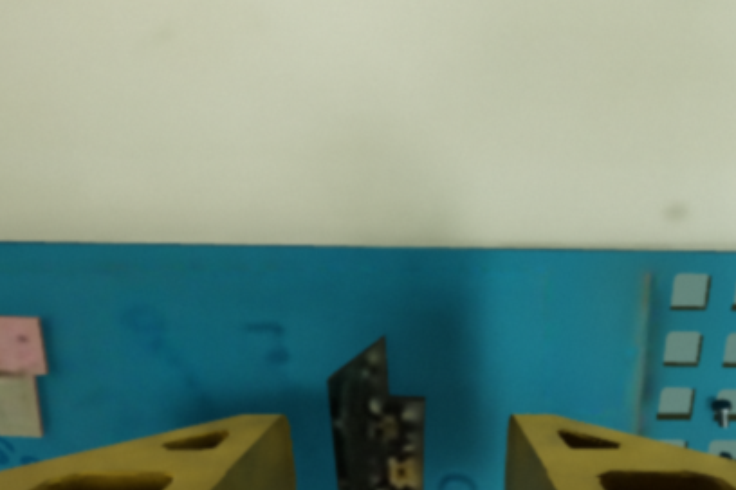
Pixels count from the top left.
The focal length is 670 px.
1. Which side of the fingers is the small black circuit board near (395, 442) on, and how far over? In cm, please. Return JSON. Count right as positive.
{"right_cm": -0.1}
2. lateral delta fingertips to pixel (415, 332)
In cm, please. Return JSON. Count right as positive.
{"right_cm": 0.2}
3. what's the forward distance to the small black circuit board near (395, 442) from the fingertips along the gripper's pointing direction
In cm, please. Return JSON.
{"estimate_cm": 1.1}
